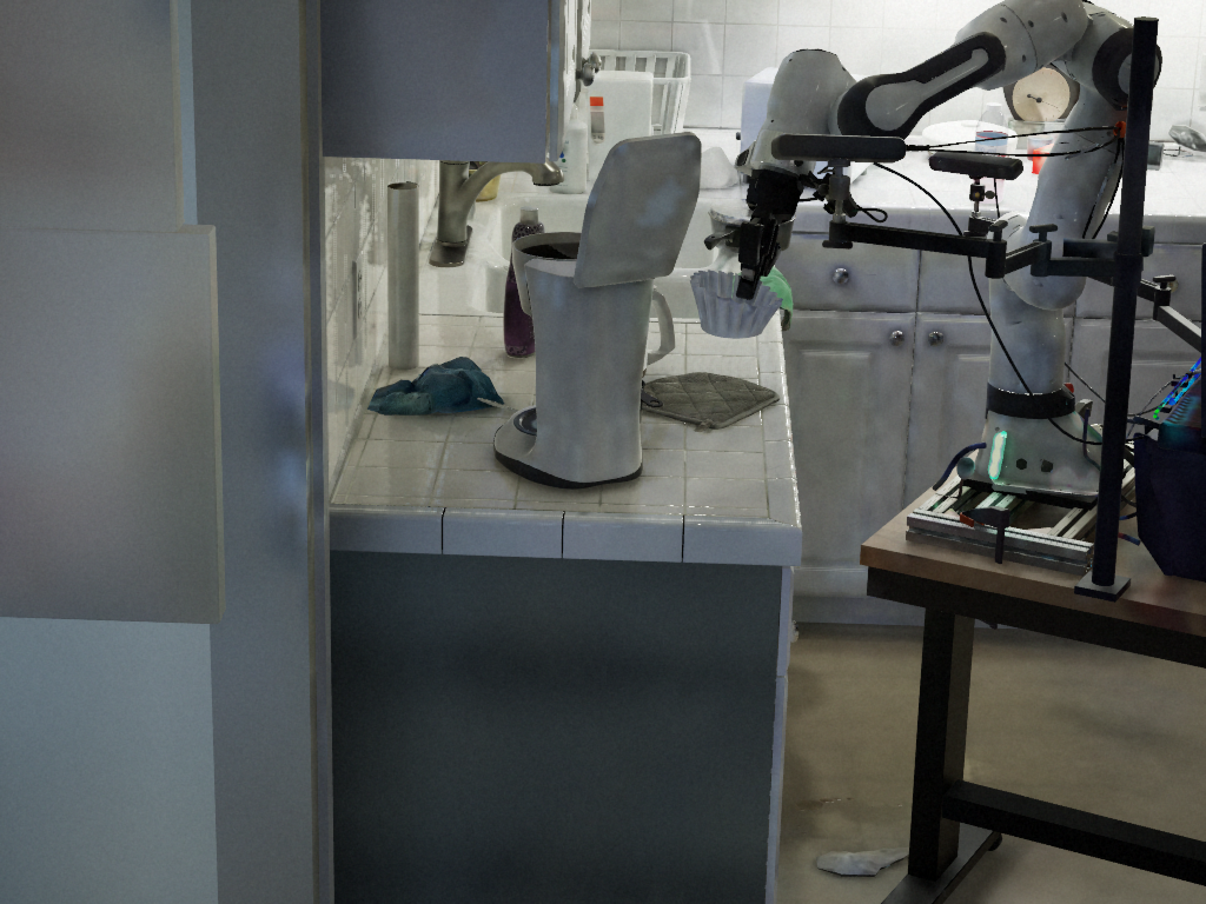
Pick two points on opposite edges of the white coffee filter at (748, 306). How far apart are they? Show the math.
Actual size ≈ 10.9 cm
Edges: (696, 301), (777, 310)
Size in the image = sqrt((777 - 696)^2 + (310 - 301)^2) = 81 px
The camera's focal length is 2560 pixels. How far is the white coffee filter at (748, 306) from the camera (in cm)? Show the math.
Distance from the camera = focal length * actual size / size in the image = 2560 * 10.9 / 81 = 344.5 cm
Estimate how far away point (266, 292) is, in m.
3.112
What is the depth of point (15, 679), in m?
3.298
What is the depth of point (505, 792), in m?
3.450
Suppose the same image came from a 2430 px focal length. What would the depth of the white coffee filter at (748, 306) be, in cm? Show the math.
Distance from the camera = focal length * actual size / size in the image = 2430 * 10.9 / 81 = 327.0 cm
